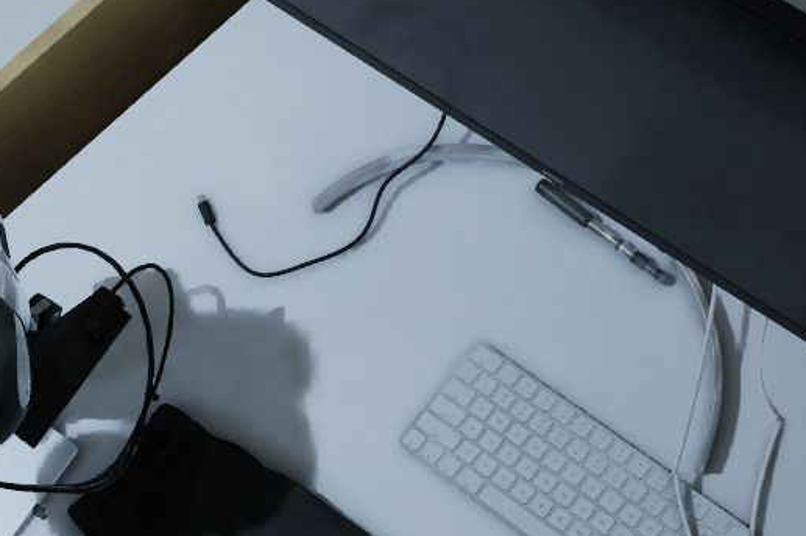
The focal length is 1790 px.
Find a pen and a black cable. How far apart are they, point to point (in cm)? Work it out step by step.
Pen: pixel (541, 186), depth ≈ 157.3 cm
Black cable: pixel (205, 212), depth ≈ 163.0 cm
Gap in the image plane ≈ 29.6 cm
Depth gap = 163.0 - 157.3 = 5.7 cm
Total distance = √(gap in the image plane² + depth gap²) = √(29.6² + 5.7²) = 30.1 cm
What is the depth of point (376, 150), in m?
1.628
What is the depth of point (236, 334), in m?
1.593
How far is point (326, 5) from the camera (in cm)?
140.6
